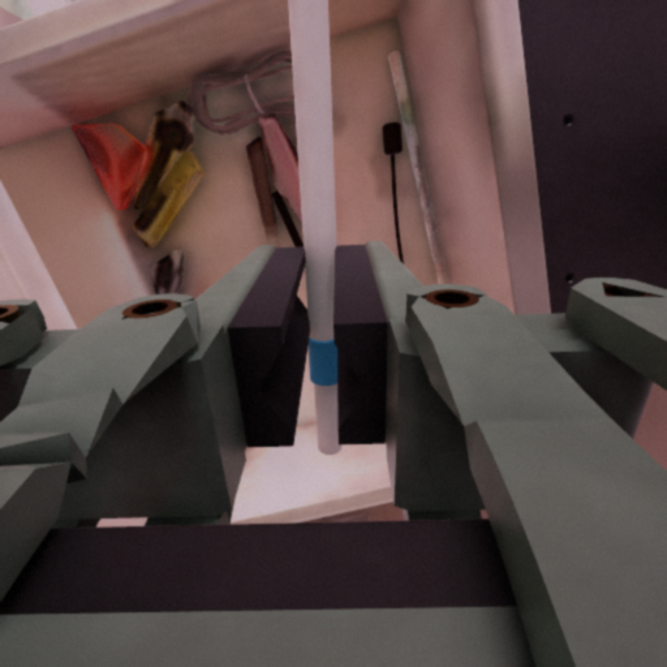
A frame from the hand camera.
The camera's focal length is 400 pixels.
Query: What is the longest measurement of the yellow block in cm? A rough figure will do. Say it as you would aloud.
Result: six centimetres
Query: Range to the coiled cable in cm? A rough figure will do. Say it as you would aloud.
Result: twenty-three centimetres
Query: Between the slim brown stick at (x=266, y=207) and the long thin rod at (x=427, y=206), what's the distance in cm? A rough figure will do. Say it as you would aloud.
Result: eleven centimetres
